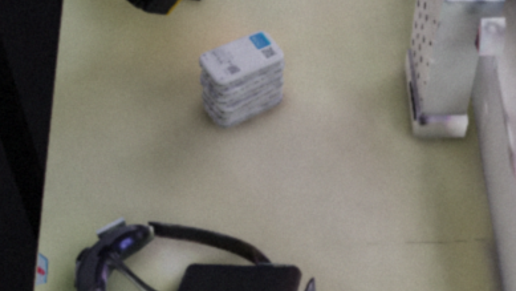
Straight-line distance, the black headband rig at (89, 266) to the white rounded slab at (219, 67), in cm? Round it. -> 31
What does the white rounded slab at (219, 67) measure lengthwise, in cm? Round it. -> 10
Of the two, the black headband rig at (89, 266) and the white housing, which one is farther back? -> white housing
